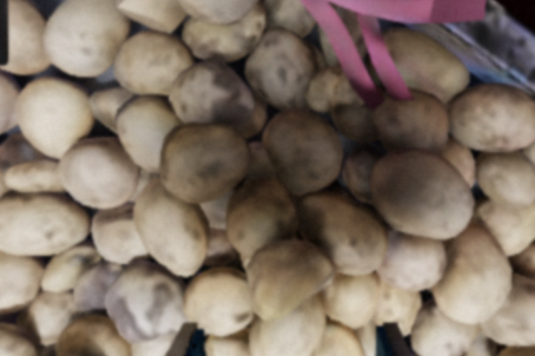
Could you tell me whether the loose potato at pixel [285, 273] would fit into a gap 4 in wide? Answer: Yes.
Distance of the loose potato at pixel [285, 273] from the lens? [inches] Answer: 7.8
